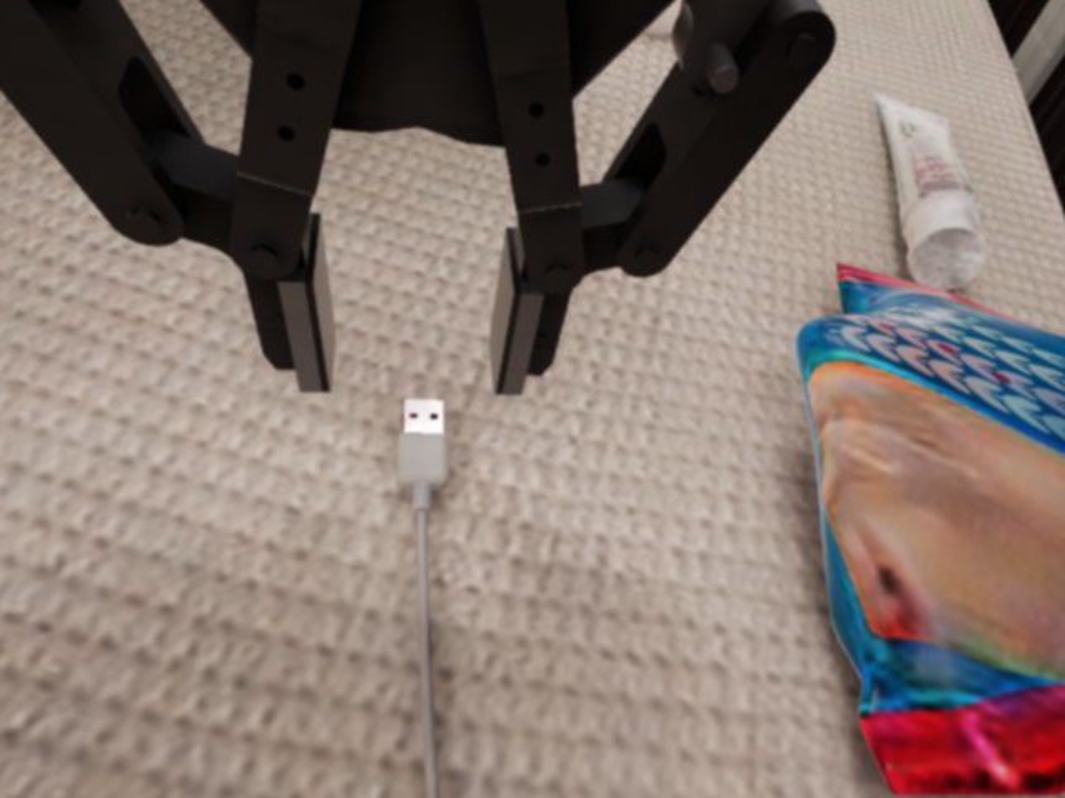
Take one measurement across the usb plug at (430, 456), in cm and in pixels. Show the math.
Real size ≈ 1.4 cm
Endpoints: (397, 456), (449, 456)
Size in the image = 449 − 397 = 52 px
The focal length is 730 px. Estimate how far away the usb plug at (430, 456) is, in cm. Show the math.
Distance from the camera = focal length × real size ÷ size in the image = 730 × 1.4 ÷ 52 = 19.7 cm
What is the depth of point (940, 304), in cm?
25.6
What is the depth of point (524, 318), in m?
0.163
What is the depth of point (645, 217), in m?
0.144
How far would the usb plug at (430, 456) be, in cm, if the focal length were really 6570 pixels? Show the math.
Distance from the camera = focal length × real size ÷ size in the image = 6570 × 1.4 ÷ 52 = 176.9 cm
